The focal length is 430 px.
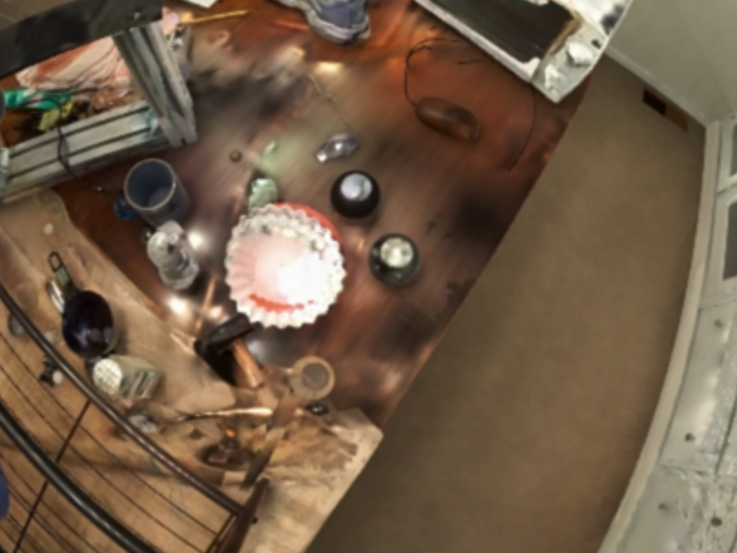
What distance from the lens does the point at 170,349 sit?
0.54m

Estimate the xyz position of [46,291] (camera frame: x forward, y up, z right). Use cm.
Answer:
(52.9, -4.0, -48.4)

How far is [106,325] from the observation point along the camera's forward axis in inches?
20.94

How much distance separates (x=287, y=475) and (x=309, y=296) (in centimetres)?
23.6

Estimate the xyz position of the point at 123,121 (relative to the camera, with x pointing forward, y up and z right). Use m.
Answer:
(0.564, 0.223, -0.385)

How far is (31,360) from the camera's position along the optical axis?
0.51 metres

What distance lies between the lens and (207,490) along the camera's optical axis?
14.78 inches

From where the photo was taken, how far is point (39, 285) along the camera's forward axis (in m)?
0.54

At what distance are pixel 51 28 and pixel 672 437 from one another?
1.90 m

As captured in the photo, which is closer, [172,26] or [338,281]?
[338,281]

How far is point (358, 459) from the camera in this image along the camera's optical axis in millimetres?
531

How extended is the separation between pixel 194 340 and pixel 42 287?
0.27 m

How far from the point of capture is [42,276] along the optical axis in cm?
53.9

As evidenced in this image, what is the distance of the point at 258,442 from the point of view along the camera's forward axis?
0.52 m

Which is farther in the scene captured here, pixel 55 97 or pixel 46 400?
pixel 55 97

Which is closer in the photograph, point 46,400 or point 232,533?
point 232,533

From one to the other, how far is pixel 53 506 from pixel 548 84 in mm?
1035
